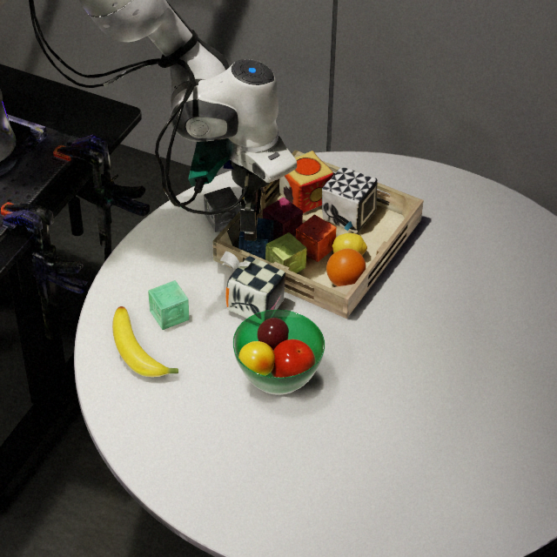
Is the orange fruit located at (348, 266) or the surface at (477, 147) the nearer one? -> The orange fruit located at (348, 266)
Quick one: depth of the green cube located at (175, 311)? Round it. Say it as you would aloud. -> Two hundred twenty-nine centimetres
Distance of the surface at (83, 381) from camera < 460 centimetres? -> Yes
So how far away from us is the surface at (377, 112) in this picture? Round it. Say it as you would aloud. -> Three hundred twenty-eight centimetres
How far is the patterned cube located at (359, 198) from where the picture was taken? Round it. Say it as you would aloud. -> Two hundred forty-two centimetres
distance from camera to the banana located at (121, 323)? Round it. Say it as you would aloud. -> Two hundred twenty-seven centimetres
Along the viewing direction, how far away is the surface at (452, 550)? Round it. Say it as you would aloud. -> Two hundred centimetres
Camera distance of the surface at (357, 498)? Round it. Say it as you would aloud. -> Two hundred seven centimetres
